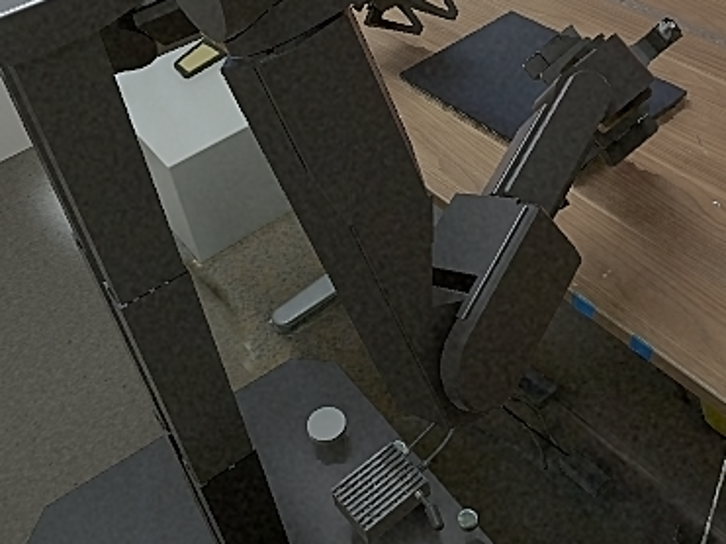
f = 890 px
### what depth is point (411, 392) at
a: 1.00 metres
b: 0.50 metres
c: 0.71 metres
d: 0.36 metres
c

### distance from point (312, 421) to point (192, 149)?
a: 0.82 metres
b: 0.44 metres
a

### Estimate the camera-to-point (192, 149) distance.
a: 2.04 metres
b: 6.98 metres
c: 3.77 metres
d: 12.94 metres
a

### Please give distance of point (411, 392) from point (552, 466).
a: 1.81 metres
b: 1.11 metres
b

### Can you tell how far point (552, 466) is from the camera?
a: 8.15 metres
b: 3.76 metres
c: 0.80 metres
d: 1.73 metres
d

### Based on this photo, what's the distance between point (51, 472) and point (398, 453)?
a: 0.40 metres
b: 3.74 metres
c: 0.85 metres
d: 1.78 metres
c

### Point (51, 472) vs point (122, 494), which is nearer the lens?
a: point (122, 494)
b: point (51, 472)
a

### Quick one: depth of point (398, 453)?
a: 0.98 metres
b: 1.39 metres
b

